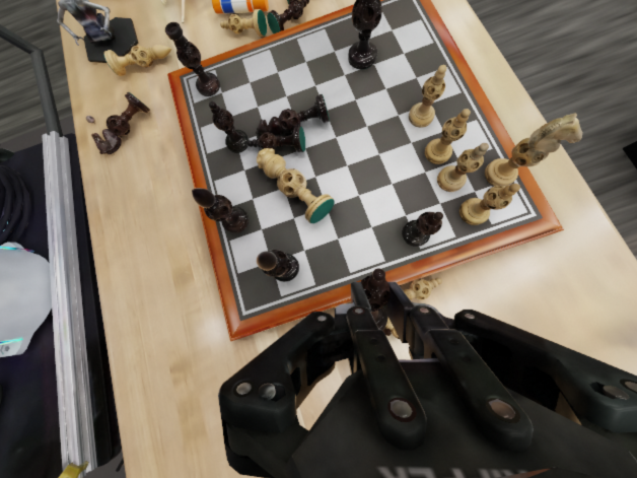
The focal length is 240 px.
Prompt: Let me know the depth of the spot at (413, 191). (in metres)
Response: 0.273 metres

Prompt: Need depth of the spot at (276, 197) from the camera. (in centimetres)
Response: 28.6 centimetres

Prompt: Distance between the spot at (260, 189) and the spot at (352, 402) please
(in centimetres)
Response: 25.6 centimetres

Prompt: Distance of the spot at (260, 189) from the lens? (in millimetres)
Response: 290 millimetres

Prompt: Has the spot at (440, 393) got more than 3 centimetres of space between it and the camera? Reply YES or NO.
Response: YES

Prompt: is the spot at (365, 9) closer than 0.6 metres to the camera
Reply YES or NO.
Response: YES

